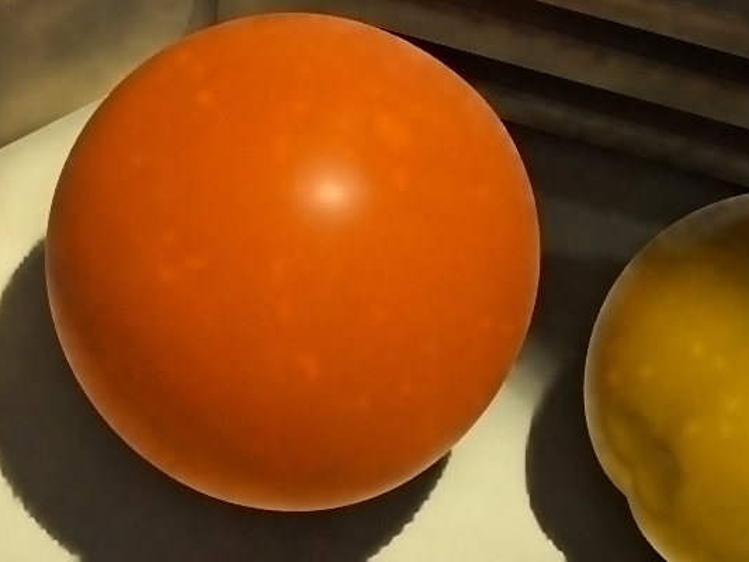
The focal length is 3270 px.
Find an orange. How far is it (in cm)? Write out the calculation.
Position in the image: (273, 238)
Edge pixels: (163, 472), (417, 47)
Span in the image = sqrt((417 - 163)**2 + (472 - 47)**2) = 495 px
Physical span ~ 7.0 cm
Distance from the camera = focal length * physical span / span in the image = 3270 * 7.0 / 495 = 46.2 cm
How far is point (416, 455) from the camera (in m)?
0.459
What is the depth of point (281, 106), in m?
0.450
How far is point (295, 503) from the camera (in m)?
0.462
